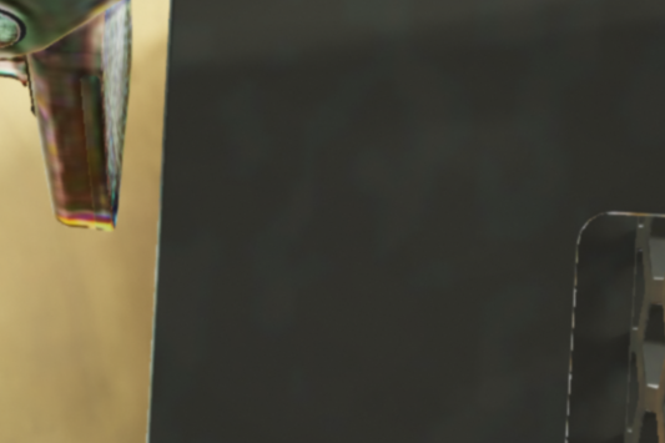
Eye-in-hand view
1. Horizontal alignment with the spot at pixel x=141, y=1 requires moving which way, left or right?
left
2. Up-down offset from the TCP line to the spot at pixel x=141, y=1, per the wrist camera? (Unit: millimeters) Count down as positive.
-79
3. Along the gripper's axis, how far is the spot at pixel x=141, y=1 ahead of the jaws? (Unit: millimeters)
81
